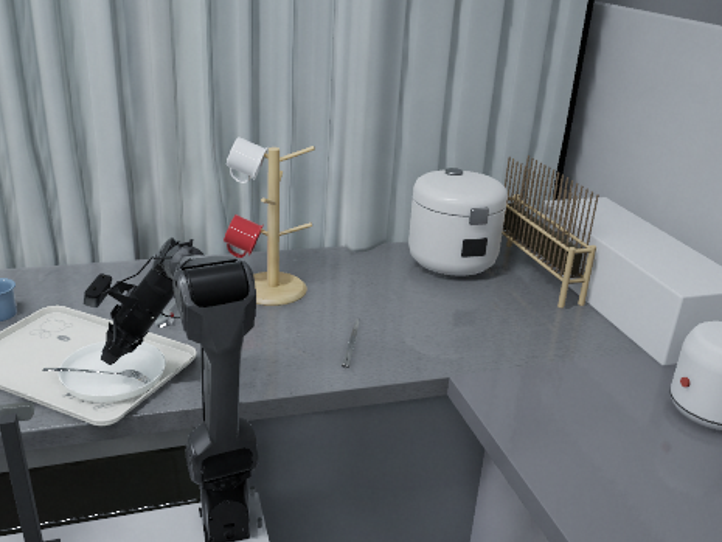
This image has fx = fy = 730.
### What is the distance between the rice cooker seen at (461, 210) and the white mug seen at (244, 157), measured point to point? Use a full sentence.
distance from the rice cooker seen at (461, 210) to the white mug seen at (244, 157) is roughly 49 cm

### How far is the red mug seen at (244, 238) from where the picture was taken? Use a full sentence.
Relative to the camera, the red mug seen at (244, 238) sits at a depth of 156 cm.

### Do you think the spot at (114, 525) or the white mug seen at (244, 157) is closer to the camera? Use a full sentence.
Of the spot at (114, 525) and the white mug seen at (244, 157), the shallower in depth is the spot at (114, 525).

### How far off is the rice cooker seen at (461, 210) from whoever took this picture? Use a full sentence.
The distance between the lens and the rice cooker seen at (461, 210) is 164 cm.

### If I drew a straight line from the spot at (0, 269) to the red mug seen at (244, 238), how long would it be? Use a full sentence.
Between the spot at (0, 269) and the red mug seen at (244, 238), the distance is 58 cm.

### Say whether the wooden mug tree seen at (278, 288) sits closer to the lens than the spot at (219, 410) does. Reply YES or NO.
NO

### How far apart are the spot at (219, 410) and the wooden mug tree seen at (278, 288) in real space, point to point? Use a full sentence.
Going straight from the spot at (219, 410) to the wooden mug tree seen at (278, 288) covers 65 cm.

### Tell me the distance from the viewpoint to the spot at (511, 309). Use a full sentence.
From the look of it, the spot at (511, 309) is 162 cm from the camera.

